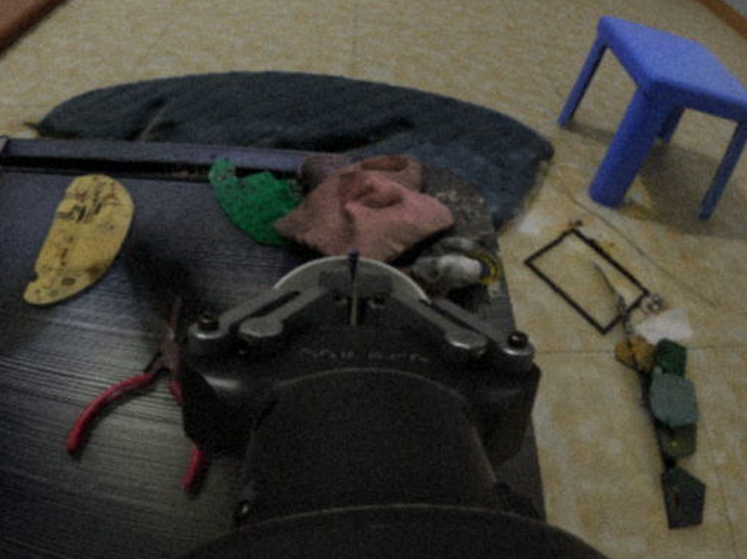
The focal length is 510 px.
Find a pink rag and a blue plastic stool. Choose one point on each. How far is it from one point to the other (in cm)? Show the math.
Pink rag: at (354, 212), depth ≈ 32.7 cm
Blue plastic stool: at (670, 62), depth ≈ 71.5 cm
Offset across the image ≈ 60.4 cm
Depth offset = 71.5 − 32.7 = 38.8 cm
Straight-line distance = √(offset across the image² + depth offset²) = √(60.4² + 38.8²) = 71.8 cm
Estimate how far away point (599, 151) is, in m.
0.959
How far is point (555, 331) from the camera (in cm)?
63.5
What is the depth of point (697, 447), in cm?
50.8
